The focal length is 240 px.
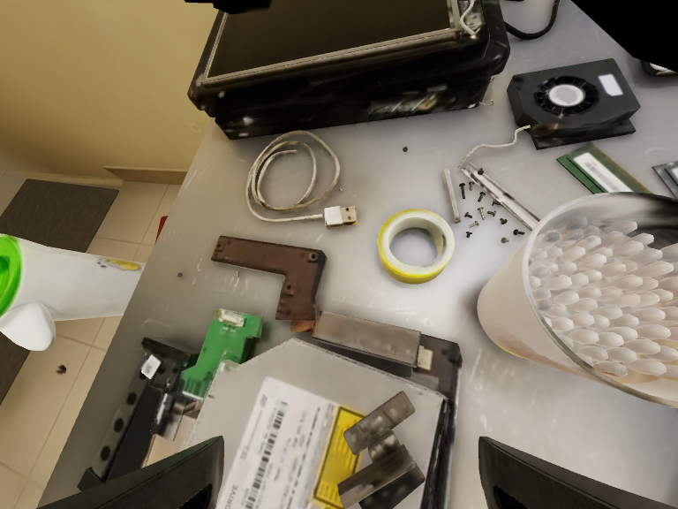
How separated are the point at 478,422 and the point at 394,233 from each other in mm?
125

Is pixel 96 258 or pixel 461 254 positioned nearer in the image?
pixel 461 254

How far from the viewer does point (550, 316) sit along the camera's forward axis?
0.098 meters

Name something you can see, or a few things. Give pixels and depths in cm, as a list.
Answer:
- black cooling fan (555, 112): 18.6 cm
- yellow white tape roll (437, 231): 16.4 cm
- green ram stick (583, 169): 17.3 cm
- metal hinge (382, 485): 11.8 cm
- grey-brown rectangular block (391, 346): 13.9 cm

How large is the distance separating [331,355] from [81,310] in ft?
1.452

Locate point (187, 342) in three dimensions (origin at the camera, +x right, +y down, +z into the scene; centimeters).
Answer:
(-12.1, 7.0, 19.5)

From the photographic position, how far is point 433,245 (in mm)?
180

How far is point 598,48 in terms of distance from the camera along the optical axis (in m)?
0.207

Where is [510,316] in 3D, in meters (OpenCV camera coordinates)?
(0.073, 0.026, 0.103)

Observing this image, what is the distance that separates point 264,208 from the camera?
0.224m

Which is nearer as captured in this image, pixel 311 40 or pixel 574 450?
pixel 574 450

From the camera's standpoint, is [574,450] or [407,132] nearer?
[574,450]

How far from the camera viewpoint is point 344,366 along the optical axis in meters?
0.142

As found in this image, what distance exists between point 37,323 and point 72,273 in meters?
0.080

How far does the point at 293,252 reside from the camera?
0.642 feet

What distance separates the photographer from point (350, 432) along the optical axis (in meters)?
0.130

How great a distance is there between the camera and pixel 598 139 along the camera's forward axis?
0.587 ft

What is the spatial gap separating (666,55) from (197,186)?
11.71 inches
